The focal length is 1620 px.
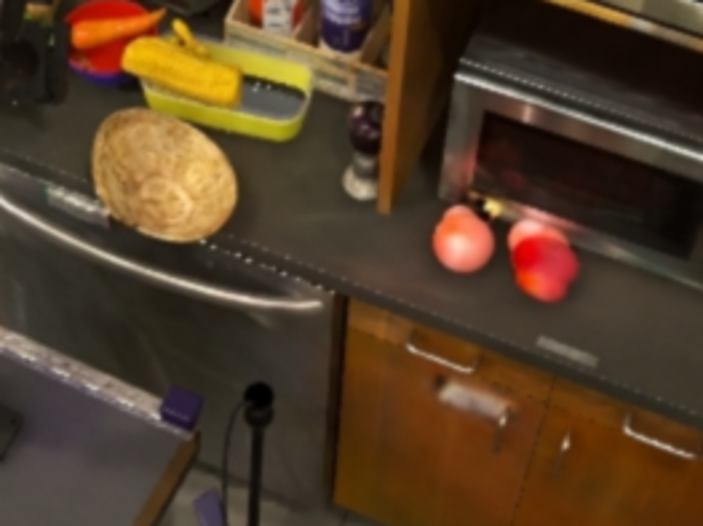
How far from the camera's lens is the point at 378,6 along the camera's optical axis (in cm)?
234.8

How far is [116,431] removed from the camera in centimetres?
201.4

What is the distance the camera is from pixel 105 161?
217.2 centimetres

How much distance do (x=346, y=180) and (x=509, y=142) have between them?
0.263 m

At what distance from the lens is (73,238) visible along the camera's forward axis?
224.8 cm

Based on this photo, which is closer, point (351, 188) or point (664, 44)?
point (664, 44)

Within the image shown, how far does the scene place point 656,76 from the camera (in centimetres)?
199.3

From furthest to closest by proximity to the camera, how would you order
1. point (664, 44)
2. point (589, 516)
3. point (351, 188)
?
point (589, 516) > point (351, 188) > point (664, 44)

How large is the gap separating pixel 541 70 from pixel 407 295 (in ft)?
1.153

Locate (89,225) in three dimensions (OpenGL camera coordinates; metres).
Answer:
(-0.375, 0.053, -2.300)

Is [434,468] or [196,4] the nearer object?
[196,4]

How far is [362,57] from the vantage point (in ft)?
7.370

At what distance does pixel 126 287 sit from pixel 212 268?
20.6 centimetres

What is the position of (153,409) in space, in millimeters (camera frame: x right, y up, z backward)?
(-245, -182, -2003)

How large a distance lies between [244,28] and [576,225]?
543 mm

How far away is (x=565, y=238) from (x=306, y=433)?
61.8cm

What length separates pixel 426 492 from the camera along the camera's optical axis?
2.601 m

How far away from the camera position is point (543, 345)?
82.61 inches

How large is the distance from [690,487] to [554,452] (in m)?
0.196

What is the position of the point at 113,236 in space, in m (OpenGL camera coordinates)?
(-0.340, 0.038, -2.296)

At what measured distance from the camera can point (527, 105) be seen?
6.487 feet

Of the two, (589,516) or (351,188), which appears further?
(589,516)

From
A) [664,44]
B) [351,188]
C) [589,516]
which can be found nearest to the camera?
[664,44]
